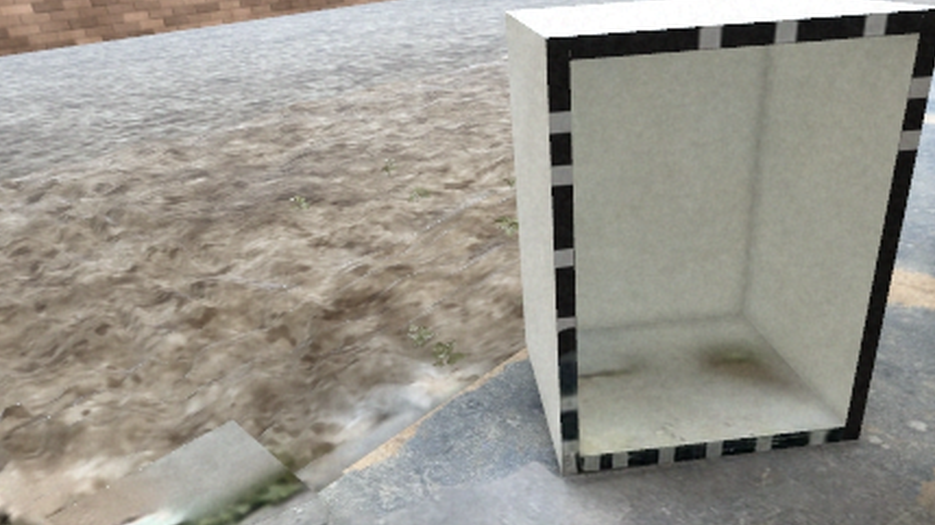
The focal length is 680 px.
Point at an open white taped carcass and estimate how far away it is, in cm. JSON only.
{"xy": [648, 184], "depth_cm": 87.9}
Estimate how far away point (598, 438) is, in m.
0.750
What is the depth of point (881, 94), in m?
0.622
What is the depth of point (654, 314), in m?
0.965
